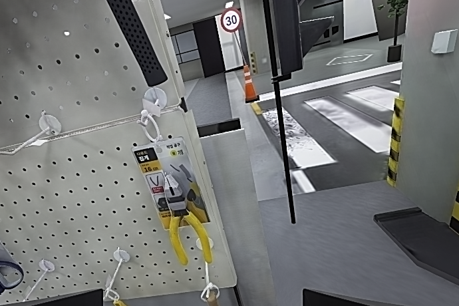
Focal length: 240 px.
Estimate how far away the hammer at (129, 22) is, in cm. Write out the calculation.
True span ≈ 2.2 cm
Opposite edges: (119, 27), (139, 18)
Span in pixels = sqrt((139 - 119)^2 + (27 - 18)^2) = 22 px
Depth = focal length * true span / span in pixels = 240 * 2.2 / 22 = 24.0 cm
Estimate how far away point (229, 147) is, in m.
0.401
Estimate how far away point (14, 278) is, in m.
0.533
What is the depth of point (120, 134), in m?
0.366
